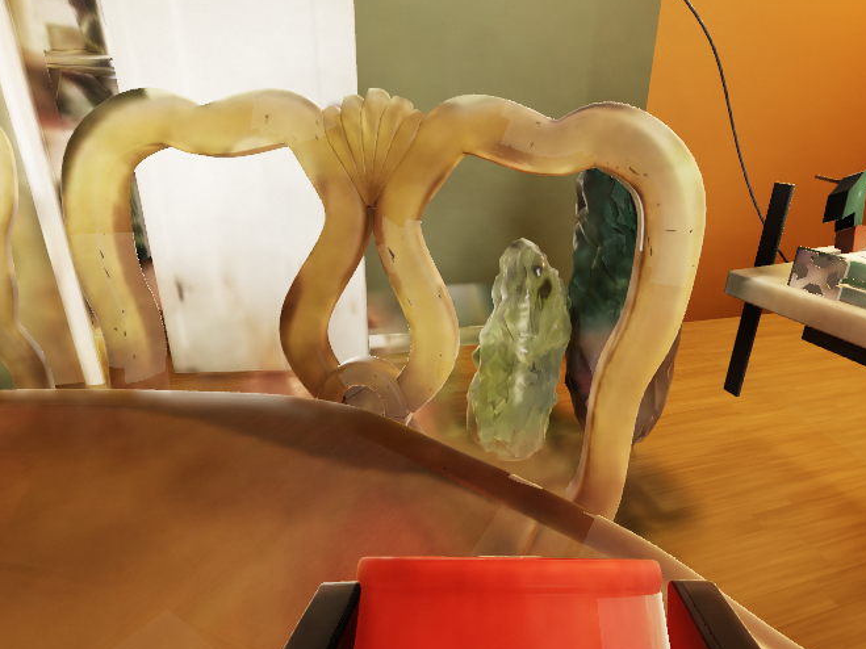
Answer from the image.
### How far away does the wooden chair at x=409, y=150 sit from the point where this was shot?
329 mm

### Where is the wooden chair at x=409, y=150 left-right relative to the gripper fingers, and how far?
left 60 mm

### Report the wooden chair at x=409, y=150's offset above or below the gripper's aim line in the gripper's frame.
up 150 mm

